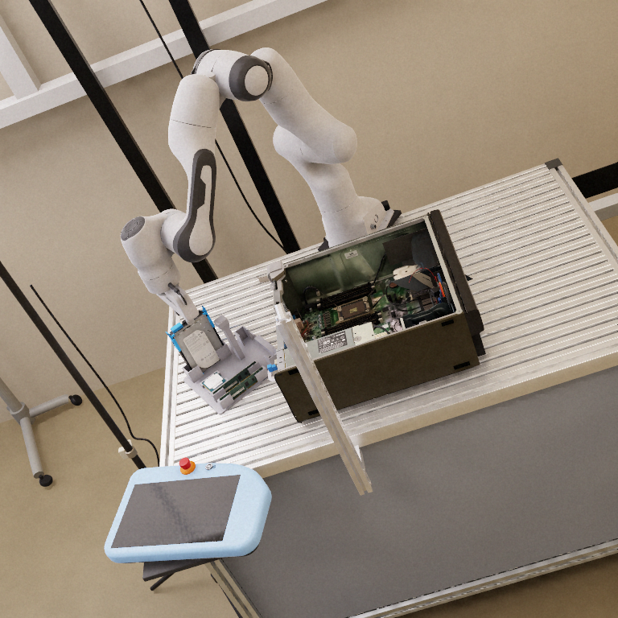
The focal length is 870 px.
Prompt: The hard drive caddy near column 197, row 342 or the robot teach pendant near column 184, row 523: which one is nearer the camera? Answer in JSON.
Response: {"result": "robot teach pendant"}

Prompt: How far from the camera would you say the grey stand near column 14, row 407 is, in m? Answer in JSON.
Response: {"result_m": 3.70}

Prompt: What's the range from the camera to pixel column 133, row 117, in m? Answer in JSON.
Response: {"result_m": 3.10}

Prompt: Estimate how far from the lens the grey parts holder near column 241, row 356 is. Give it in m. Answer in JSON.
Response: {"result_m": 2.28}

Prompt: Is the distance from the camera to pixel column 491, row 276 greater than the distance to pixel column 5, row 249? Answer in JSON.
Response: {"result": false}

Prompt: what is distance between the hard drive caddy near column 197, row 342 and the grey parts holder near column 241, row 356
Give it in m. Answer in JSON.
Response: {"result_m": 0.12}

Prompt: I'd like the distance from the camera to pixel column 474, row 485. Give it in m. Answer in JSON.
Response: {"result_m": 2.11}

Prompt: Camera distance of pixel column 156, row 56, in m? Answer in JSON.
Response: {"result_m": 2.89}

